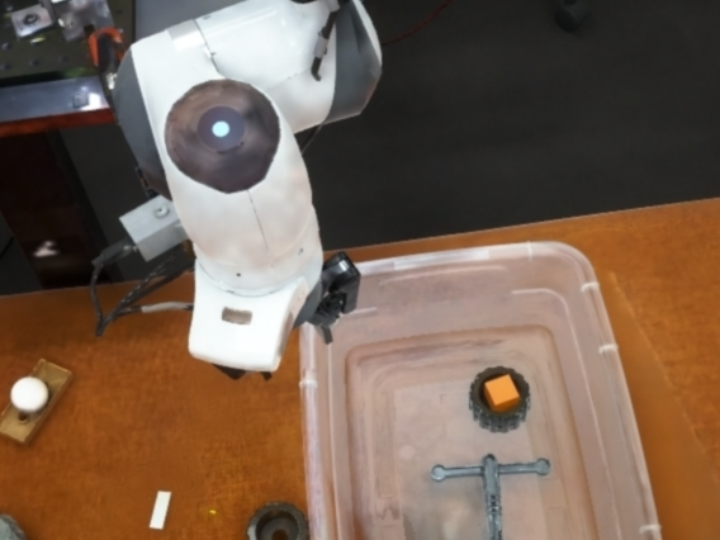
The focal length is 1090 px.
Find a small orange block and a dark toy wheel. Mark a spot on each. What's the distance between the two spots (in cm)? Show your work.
Small orange block: at (503, 399), depth ≈ 104.5 cm
Dark toy wheel: at (479, 415), depth ≈ 105.1 cm
Difference in the image plane ≈ 2.7 cm
Depth difference = 105.1 - 104.5 = 0.6 cm
Distance = √(difference in the image plane² + depth difference²) = √(2.7² + 0.6²) = 2.8 cm
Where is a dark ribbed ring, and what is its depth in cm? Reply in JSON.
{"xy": [268, 515], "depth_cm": 102.3}
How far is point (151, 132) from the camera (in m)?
0.701
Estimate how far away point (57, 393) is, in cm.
112.4
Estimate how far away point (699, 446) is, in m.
1.054
